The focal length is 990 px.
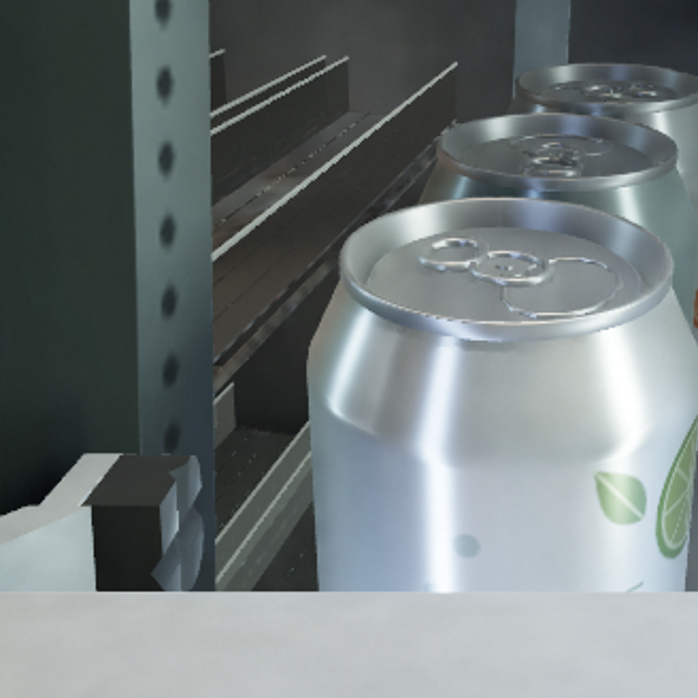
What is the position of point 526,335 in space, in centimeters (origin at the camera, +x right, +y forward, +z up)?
(2.5, 13.6, 0.2)

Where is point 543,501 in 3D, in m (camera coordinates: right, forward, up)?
(0.028, 0.142, -0.021)

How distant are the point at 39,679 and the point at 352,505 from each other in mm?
80

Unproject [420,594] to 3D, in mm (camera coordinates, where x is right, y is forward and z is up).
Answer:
(7, 89, -20)

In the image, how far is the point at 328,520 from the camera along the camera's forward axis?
16.6 cm

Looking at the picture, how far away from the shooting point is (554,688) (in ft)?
0.247

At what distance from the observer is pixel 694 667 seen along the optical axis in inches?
2.99

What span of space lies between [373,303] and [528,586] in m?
0.047

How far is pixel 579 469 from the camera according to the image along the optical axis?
5.51 inches

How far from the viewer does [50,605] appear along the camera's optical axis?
0.297 ft

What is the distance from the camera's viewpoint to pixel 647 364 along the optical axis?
0.470ft

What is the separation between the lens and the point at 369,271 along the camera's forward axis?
17.0 cm

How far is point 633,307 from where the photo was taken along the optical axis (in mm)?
140

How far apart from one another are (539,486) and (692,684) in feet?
0.218

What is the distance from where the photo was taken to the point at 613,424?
14.0 centimetres
